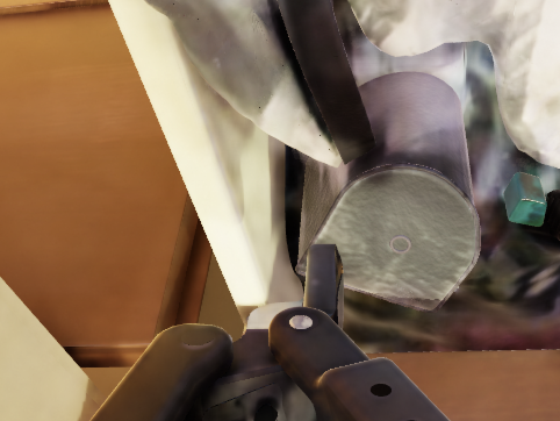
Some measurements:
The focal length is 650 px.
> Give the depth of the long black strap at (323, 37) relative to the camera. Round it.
17 centimetres
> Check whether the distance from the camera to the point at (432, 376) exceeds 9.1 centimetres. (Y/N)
Y
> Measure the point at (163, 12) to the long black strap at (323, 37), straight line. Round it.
4 centimetres
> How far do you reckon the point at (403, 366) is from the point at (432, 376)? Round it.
1 centimetre
